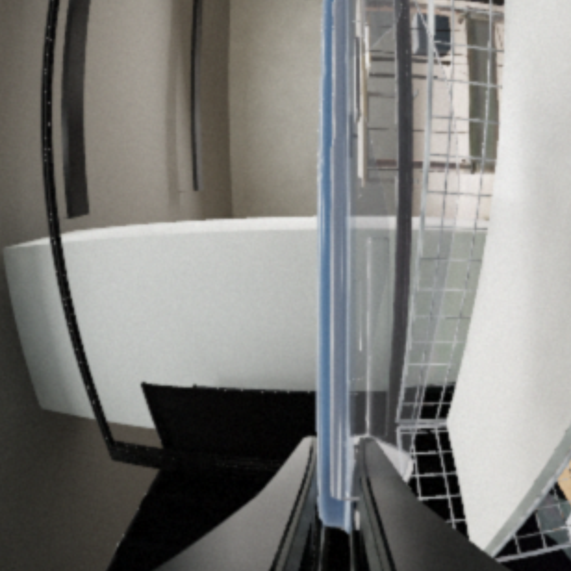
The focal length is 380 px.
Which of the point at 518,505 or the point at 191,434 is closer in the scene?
the point at 518,505

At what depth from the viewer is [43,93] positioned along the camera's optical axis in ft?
3.197

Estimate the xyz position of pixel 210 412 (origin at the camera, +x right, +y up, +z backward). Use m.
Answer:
(-0.278, -0.454, -1.304)

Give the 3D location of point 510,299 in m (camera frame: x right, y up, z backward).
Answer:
(0.133, -0.008, -0.198)

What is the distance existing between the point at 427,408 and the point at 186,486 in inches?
37.53

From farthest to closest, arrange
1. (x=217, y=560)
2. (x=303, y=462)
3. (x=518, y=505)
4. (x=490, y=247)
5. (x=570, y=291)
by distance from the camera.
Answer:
1. (x=490, y=247)
2. (x=518, y=505)
3. (x=570, y=291)
4. (x=303, y=462)
5. (x=217, y=560)

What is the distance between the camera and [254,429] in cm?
131.4

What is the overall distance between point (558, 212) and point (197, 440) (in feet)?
4.855

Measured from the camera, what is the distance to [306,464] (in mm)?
75

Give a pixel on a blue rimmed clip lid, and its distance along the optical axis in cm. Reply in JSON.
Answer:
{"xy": [388, 136], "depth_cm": 7.1}

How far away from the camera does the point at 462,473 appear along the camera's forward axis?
0.264 meters

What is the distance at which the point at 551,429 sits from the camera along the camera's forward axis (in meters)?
0.139

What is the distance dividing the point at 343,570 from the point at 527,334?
3.565ft

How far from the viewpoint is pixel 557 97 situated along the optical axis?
0.129 meters

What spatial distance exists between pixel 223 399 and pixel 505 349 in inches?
46.50

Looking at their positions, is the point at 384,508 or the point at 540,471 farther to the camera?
the point at 540,471

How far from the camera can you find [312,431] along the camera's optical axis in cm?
127.9

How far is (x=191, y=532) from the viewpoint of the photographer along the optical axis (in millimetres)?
1075
